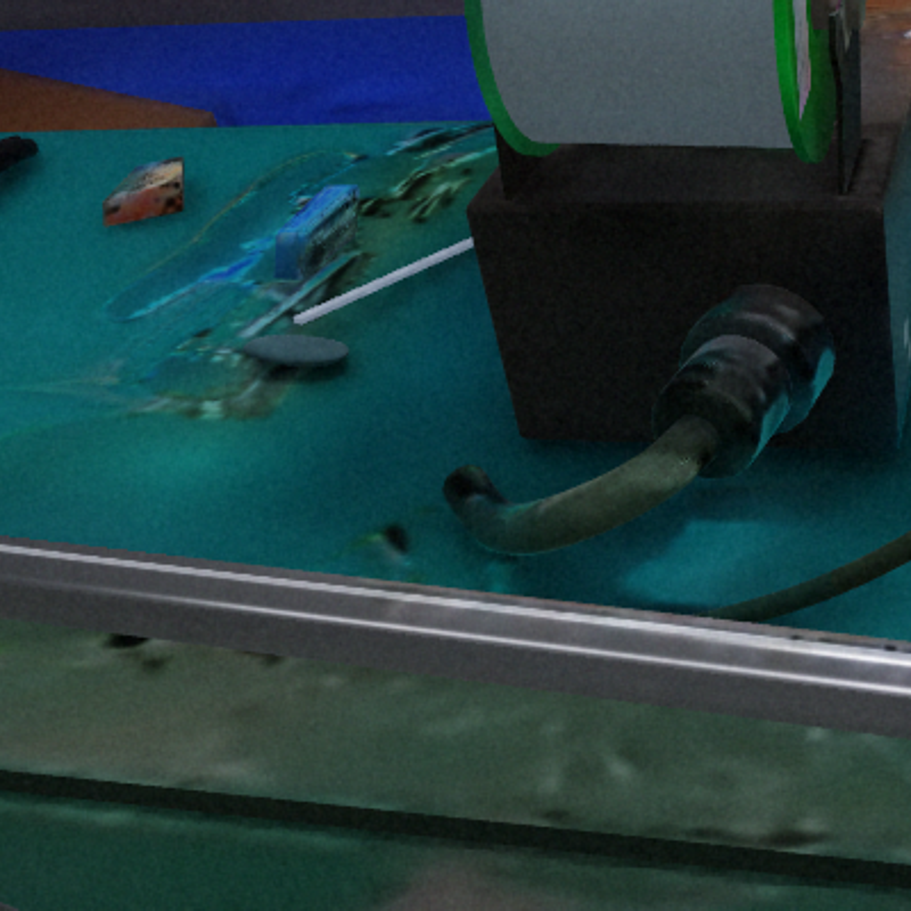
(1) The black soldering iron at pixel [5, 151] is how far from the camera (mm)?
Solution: 585
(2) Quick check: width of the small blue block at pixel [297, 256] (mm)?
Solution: 19
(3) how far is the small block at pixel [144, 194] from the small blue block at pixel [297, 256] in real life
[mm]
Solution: 96
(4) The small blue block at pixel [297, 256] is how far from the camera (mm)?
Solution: 480
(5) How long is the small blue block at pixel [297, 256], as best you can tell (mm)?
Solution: 40
